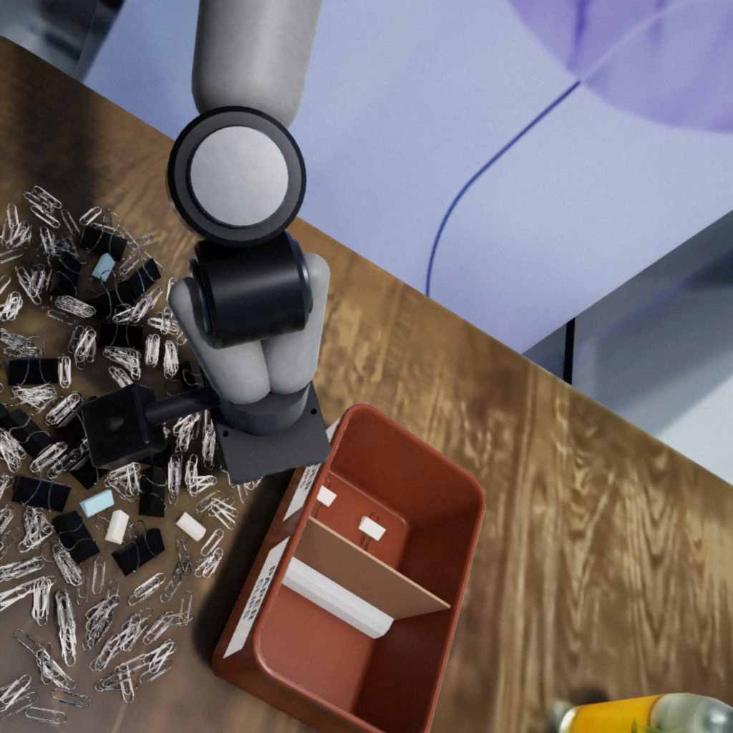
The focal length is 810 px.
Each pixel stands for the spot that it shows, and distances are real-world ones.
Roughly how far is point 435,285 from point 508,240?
15.0 centimetres

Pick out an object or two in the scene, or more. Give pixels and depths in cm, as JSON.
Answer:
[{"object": "cream binder clip", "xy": [116, 530], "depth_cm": 53.8}, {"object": "black binder clip", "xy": [139, 545], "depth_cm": 53.8}]

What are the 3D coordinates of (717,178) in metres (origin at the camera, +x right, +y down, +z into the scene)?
(0.406, -0.217, 0.934)

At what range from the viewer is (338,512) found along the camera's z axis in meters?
0.65

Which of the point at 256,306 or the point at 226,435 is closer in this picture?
the point at 256,306

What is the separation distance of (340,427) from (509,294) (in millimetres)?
650

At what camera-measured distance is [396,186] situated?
1.18 metres

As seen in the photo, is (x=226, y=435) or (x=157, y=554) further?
(x=157, y=554)

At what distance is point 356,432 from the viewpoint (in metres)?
0.62

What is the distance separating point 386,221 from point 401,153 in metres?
0.11

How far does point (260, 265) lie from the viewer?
406mm

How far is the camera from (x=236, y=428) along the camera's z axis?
503 mm

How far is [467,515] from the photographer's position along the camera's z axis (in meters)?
0.63

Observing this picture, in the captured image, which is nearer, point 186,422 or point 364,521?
point 186,422

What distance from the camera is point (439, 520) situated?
2.136 feet

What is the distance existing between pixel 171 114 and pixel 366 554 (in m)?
1.03

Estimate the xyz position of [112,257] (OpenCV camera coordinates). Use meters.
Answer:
(-0.198, -0.085, 0.629)

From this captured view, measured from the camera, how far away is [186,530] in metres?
0.57
